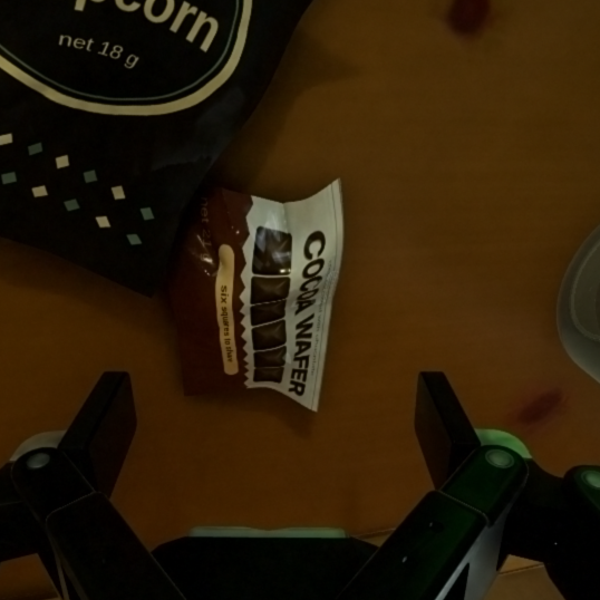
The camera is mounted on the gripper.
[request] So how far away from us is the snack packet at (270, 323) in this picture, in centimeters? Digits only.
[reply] 21.3
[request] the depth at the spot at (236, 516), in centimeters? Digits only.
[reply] 29.5
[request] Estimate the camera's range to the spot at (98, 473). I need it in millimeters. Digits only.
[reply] 128
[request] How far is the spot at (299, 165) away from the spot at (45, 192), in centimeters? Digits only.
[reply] 10.2
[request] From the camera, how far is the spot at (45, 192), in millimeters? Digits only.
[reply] 180
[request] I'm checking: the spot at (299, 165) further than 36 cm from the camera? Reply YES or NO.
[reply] NO
